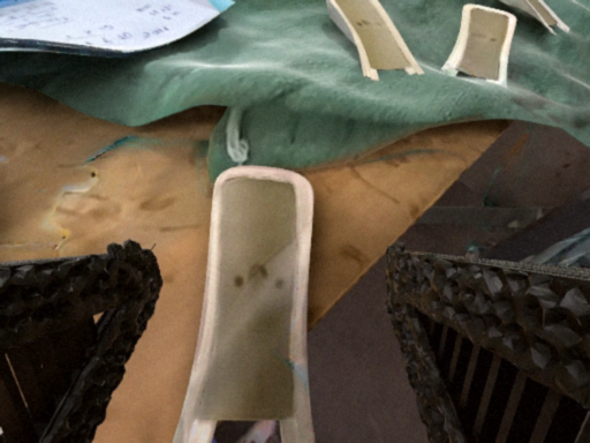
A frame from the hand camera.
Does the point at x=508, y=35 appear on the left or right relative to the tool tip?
Right

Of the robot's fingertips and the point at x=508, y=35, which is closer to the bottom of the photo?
The robot's fingertips

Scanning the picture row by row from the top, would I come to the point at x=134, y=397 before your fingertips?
No

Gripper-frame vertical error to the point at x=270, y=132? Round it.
Up 4 centimetres

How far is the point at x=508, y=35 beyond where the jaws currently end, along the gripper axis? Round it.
22 centimetres

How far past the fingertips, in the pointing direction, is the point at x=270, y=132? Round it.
10 centimetres

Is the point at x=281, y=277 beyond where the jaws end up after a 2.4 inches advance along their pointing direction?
No

